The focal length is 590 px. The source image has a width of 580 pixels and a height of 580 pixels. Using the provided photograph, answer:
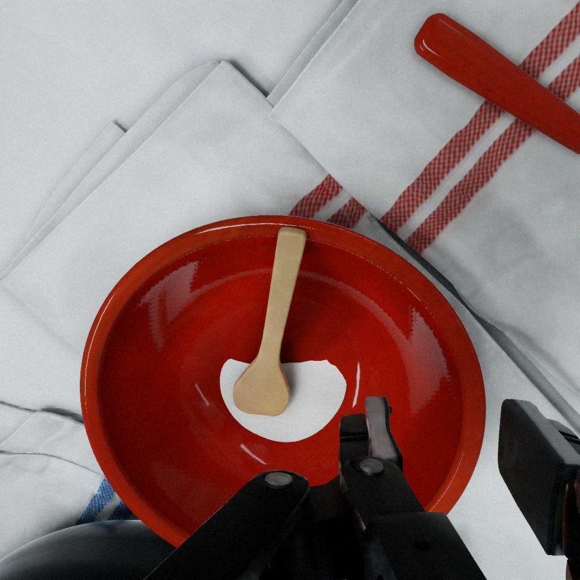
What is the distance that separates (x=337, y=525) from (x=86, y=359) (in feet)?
0.507

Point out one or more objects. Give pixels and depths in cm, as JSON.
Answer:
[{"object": "wooden utensil", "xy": [264, 381], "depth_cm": 27.2}]

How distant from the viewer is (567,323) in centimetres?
26.4

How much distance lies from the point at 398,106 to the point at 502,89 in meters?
0.040

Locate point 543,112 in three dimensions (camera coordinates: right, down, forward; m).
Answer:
(0.100, -0.070, 0.234)

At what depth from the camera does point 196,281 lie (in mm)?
250

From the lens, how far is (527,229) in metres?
0.252

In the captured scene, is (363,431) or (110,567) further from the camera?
(110,567)

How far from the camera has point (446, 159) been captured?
247 mm

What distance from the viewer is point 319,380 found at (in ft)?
0.934

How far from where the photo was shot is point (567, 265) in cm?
25.6

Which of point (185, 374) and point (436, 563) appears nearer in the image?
point (436, 563)

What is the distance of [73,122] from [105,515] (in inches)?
8.27

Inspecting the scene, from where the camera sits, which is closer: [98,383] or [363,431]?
[363,431]

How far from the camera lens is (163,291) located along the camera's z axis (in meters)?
0.242

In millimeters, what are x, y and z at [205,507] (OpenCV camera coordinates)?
(-39, 99, 271)

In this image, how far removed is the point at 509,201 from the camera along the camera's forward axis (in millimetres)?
249

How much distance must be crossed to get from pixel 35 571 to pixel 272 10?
0.882 feet
